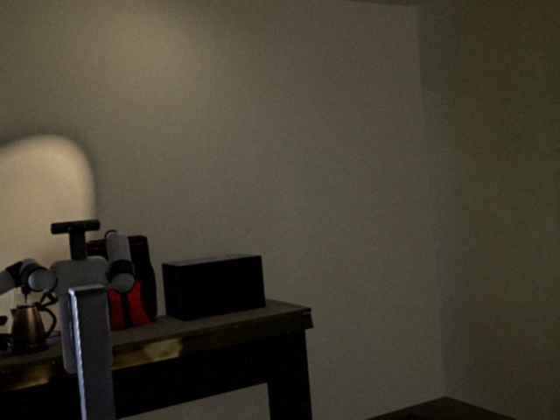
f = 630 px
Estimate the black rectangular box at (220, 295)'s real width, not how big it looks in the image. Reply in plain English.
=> It's about 0.33 m across.
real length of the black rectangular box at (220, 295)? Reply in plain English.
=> 0.54 m or so.
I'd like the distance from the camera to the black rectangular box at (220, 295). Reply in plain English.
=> Around 3.33 m.
